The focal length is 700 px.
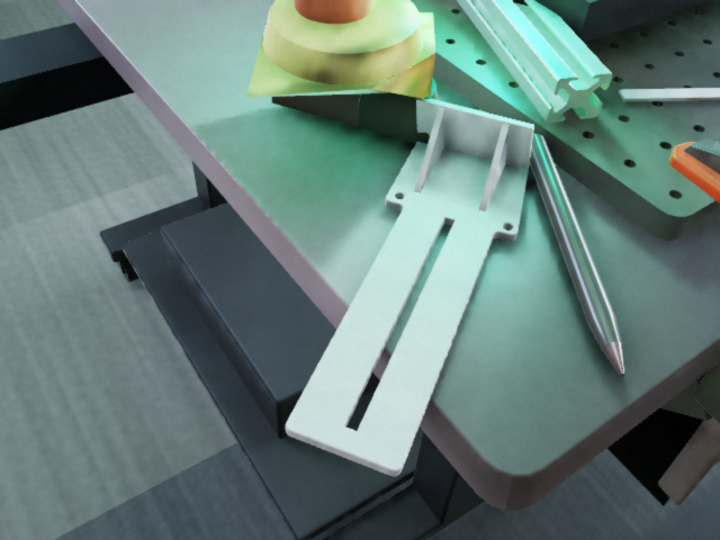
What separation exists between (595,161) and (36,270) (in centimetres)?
130.2

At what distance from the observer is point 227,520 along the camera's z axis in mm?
1056

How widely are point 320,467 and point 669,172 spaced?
2.516ft

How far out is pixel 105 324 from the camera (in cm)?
130.0

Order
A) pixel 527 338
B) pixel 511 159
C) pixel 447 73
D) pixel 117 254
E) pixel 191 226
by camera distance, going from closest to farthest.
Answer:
pixel 527 338
pixel 511 159
pixel 447 73
pixel 191 226
pixel 117 254

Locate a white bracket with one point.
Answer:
(464,192)

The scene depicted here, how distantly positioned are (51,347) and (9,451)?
0.208m

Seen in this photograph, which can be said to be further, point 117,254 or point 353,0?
point 117,254

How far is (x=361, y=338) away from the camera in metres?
0.255

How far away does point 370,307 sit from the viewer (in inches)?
10.45

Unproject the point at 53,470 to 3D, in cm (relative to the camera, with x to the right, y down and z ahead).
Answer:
(-48.1, 31.5, 109.8)

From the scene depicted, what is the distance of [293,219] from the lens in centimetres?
30.4

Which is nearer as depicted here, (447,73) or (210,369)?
(447,73)

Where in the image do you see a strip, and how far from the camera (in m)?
(674, 96), 0.353 m

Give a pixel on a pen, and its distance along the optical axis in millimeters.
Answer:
(586, 279), 272 millimeters

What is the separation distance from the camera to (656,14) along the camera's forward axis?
0.378m

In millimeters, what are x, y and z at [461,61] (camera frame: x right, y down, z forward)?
(54, -111, 372)

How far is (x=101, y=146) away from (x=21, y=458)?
2.669 ft

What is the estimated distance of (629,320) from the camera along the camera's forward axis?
273 mm

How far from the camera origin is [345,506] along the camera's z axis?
945 millimetres
